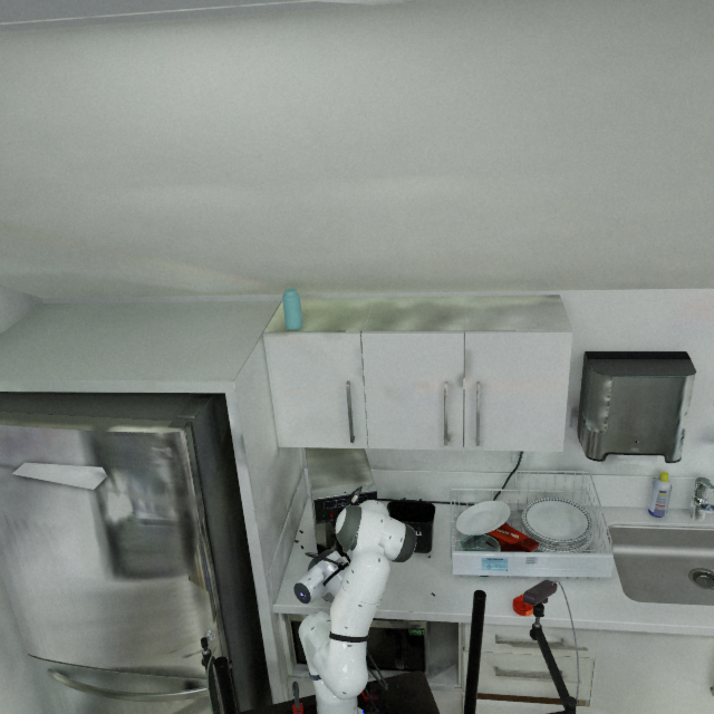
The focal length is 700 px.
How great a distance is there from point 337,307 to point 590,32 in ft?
5.621

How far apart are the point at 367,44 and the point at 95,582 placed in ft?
6.420

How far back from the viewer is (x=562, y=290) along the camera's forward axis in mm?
2507

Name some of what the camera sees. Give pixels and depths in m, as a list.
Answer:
- cabinet door (334, 362): 2.385 m
- white plate (566, 514): 2.751 m
- teal bottle (293, 296): 2.334 m
- white dish rack (473, 558): 2.491 m

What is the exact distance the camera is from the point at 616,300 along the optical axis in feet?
8.195

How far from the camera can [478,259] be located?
206.5 cm

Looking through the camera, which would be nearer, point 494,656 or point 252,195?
point 252,195

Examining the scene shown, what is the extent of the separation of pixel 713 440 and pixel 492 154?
1936mm

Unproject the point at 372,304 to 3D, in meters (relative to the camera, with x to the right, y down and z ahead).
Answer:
(0.055, -0.193, 2.550)

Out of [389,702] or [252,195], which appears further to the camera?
[389,702]

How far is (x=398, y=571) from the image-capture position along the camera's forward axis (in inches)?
102.92

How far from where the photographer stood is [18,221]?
1.741 metres

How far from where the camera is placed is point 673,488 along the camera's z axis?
2.796 m

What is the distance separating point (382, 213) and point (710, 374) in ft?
5.274

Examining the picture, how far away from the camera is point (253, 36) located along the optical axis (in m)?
0.902

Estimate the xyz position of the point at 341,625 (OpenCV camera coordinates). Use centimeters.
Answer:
(-3.7, 66.4, 172.9)

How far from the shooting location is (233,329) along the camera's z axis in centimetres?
243.6

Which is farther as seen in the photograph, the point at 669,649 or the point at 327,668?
the point at 669,649
